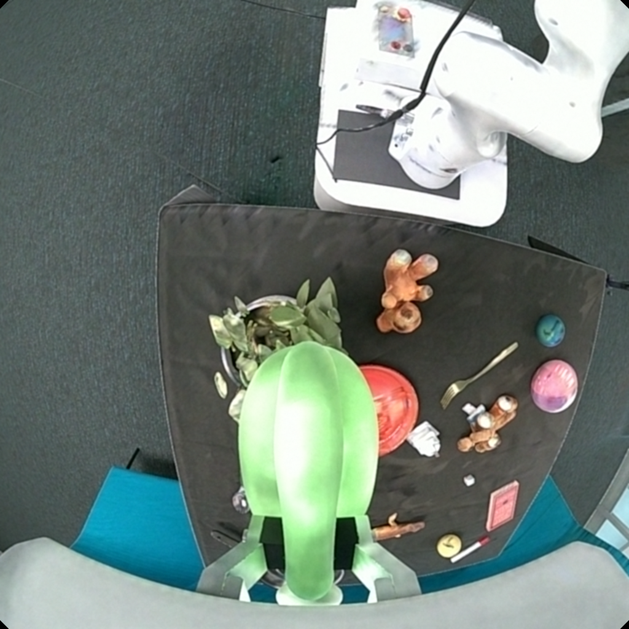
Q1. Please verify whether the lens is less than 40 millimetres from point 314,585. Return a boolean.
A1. False

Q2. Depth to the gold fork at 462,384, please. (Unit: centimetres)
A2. I'd say 52.1 centimetres.

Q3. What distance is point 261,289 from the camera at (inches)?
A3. Somewhere near 18.8 inches.

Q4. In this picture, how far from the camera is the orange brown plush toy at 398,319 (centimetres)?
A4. 44.9 centimetres.

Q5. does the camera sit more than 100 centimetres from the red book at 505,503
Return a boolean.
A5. False

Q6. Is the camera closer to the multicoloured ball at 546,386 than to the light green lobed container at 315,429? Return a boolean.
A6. False

